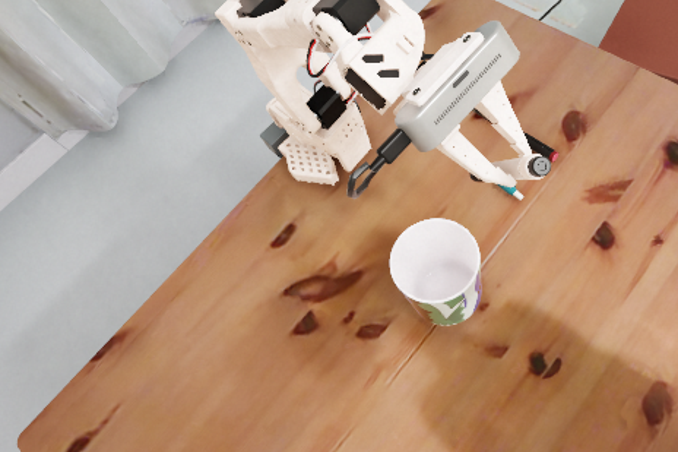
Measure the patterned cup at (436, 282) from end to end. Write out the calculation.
Actual size ≈ 10.5 cm
Edges: (433, 219), (438, 324)
Size in pixels = √((438 - 433)² + (324 - 219)²) = 105 px
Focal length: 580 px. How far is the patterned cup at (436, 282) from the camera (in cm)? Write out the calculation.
Depth = focal length × actual size / size in pixels = 580 × 10.5 / 105 = 58.0 cm
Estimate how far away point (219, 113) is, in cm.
176.6
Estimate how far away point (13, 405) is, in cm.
146.6
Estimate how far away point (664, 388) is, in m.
0.536
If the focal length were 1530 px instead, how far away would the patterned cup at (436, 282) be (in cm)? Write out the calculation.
Depth = focal length × actual size / size in pixels = 1530 × 10.5 / 105 = 153.0 cm
